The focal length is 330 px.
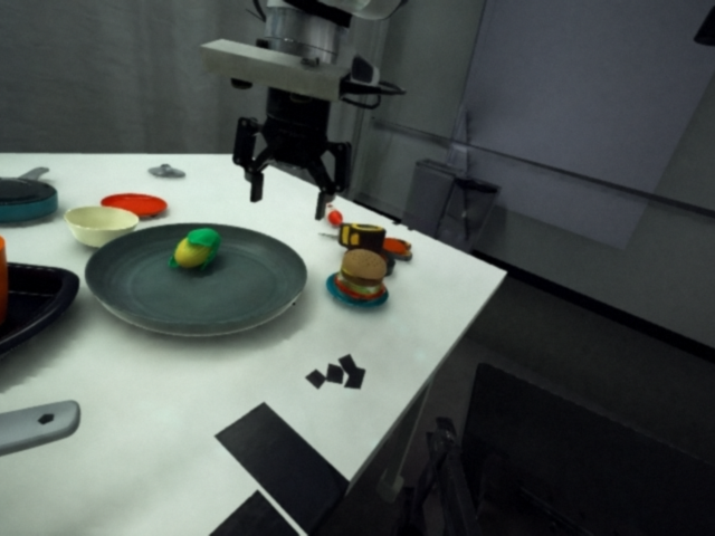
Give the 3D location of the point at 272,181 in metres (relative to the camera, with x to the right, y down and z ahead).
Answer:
(-0.237, -0.243, 0.934)

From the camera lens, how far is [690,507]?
0.993 feet

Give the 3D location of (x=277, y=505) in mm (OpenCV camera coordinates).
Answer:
(-58, 173, 244)

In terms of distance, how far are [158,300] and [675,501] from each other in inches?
22.65

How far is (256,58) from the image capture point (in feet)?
0.975

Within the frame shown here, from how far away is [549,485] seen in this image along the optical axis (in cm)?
28.1

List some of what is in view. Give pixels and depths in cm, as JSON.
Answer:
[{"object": "toy hamburger", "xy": [358, 265], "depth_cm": 46.6}, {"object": "black baking tray", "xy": [31, 286], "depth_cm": 37.0}, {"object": "grey plate", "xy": [122, 271], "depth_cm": 42.2}, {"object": "cream bowl", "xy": [87, 221], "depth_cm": 49.2}]

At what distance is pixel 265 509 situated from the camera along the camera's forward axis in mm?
240

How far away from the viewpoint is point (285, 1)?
1.057 ft

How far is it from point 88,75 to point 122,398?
1265 mm

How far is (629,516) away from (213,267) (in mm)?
536

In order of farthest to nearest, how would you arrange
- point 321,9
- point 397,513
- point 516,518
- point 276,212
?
point 397,513 > point 276,212 > point 321,9 > point 516,518

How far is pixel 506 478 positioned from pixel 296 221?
584 millimetres

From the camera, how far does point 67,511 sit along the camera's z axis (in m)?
0.218

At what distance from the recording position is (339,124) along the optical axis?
2.177 metres

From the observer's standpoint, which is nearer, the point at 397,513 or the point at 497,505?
the point at 497,505

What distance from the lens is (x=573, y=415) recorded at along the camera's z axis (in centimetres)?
37.8

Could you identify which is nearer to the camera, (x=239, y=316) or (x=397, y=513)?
(x=239, y=316)
